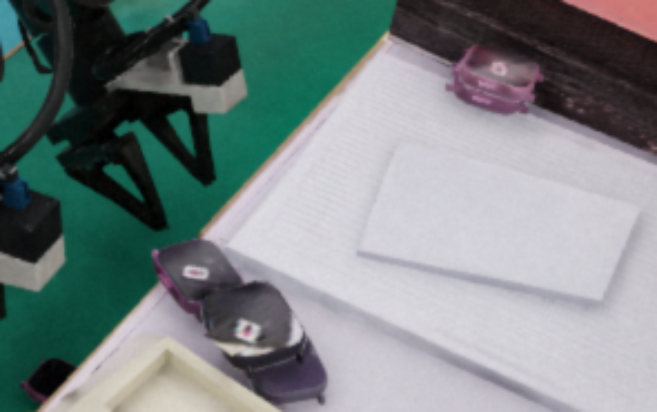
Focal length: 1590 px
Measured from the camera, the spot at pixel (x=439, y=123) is 37.0 in away.
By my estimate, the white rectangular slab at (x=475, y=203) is 34.7 in from the camera.
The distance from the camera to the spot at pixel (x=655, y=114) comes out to 37.6 in.
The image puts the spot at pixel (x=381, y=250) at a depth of 33.1 in.
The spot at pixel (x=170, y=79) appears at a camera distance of 42.1 in.
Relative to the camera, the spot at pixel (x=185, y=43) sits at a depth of 41.7 in.
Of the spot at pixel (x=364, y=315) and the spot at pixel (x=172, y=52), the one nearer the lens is the spot at pixel (x=364, y=315).
